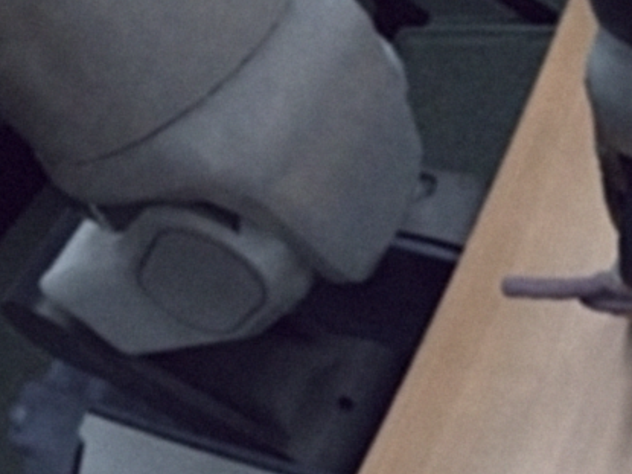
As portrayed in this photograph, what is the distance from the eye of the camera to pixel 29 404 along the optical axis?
0.863 metres

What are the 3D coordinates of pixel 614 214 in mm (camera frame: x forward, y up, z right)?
(180, 7, 77)

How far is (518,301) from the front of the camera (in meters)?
0.376

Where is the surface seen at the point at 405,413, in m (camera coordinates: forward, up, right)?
(0.359, -0.087, 0.045)

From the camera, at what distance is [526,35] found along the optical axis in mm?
1547

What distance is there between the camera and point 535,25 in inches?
59.78

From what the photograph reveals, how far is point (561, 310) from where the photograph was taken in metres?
0.361

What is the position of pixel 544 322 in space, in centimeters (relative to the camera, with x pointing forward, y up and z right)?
(36.0, -4.2, 11.6)

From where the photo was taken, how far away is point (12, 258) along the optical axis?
1914mm

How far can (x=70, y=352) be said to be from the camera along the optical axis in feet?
2.679

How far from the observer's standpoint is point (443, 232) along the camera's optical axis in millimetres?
812

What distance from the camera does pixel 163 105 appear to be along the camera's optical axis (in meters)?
0.400
